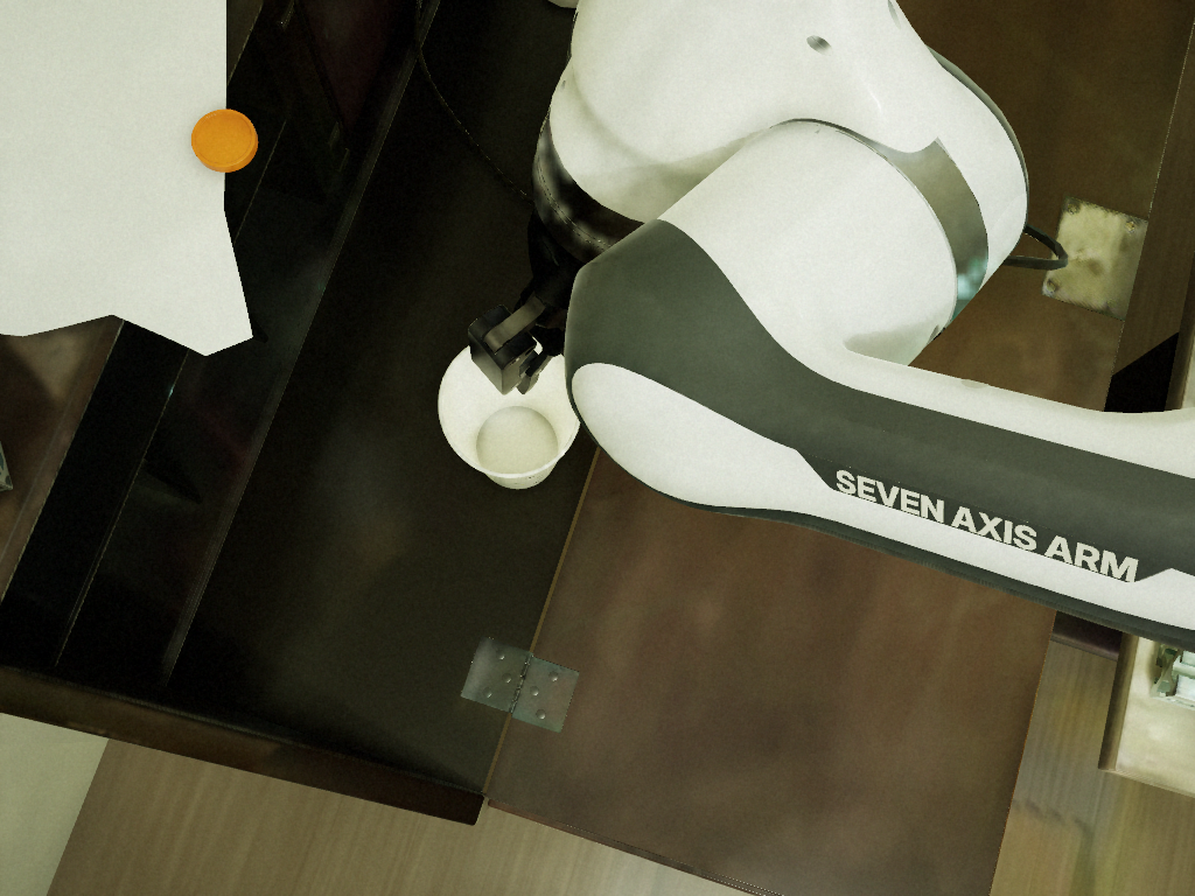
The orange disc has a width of 0.031 meters.
